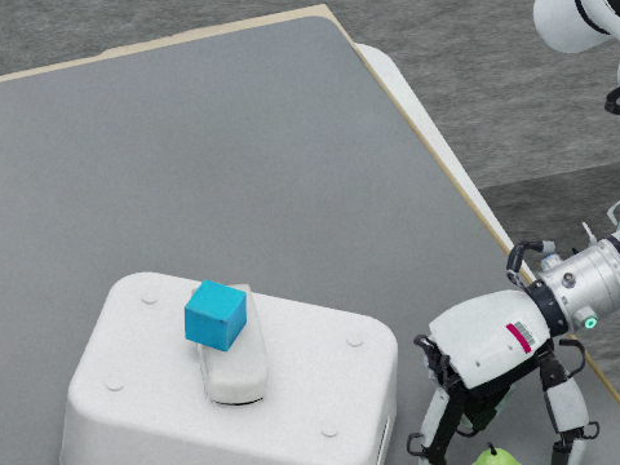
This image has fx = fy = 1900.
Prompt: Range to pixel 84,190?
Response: Pixel 84,190 sits about 1.91m away.

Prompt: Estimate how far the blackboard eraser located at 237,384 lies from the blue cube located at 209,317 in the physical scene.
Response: Around 0.06m, point to point.

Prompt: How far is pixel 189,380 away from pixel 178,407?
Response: They're about 0.03m apart.

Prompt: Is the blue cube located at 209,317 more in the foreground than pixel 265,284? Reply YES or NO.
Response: YES

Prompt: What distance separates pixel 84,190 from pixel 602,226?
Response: 1.41m

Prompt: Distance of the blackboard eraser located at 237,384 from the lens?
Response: Its depth is about 1.57m.

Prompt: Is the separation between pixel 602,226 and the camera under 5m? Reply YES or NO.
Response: YES

